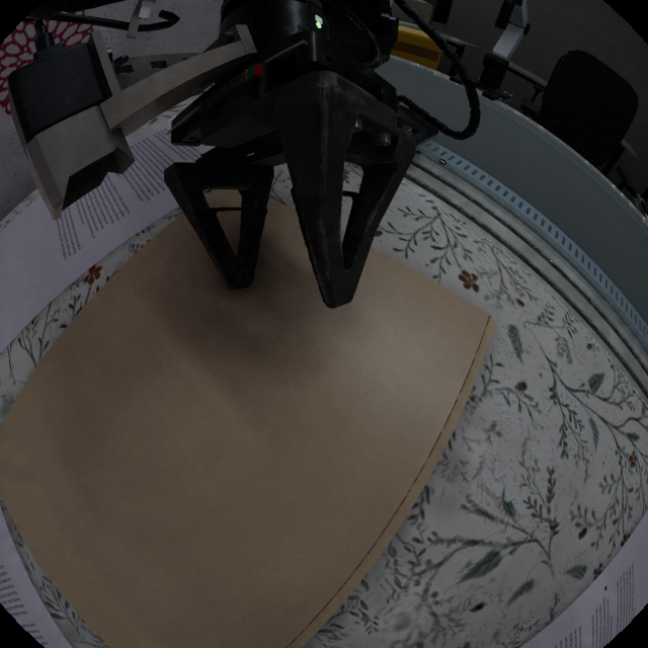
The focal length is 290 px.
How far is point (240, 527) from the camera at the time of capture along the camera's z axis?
0.110 metres

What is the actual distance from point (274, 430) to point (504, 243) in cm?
25.2

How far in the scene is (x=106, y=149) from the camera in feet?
0.185

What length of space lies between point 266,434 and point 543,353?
0.655ft

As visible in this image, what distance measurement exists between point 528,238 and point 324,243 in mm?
252

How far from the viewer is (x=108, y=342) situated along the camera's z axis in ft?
0.490

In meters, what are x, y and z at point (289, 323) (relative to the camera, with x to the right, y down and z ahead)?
(-0.019, 0.000, 0.161)

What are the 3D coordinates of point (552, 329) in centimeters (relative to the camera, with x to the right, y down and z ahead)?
(18.5, 0.5, 18.9)

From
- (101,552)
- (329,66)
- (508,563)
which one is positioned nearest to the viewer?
(329,66)

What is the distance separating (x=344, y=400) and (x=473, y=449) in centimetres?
8.5

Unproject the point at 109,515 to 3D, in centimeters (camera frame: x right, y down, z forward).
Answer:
(-11.3, 10.1, 10.3)

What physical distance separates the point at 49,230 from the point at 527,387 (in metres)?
0.444

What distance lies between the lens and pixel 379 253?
188 mm

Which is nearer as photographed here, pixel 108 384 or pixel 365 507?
pixel 365 507

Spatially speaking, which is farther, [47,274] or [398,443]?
[47,274]

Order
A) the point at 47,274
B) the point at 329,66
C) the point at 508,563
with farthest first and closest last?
the point at 47,274 > the point at 508,563 > the point at 329,66

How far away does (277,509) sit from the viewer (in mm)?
115

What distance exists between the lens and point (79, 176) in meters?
0.068

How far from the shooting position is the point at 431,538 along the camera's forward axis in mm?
122

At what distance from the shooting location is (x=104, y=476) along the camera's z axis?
113mm

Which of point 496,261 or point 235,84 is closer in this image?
point 235,84

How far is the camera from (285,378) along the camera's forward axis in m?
0.146

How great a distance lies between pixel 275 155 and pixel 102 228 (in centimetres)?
17.9
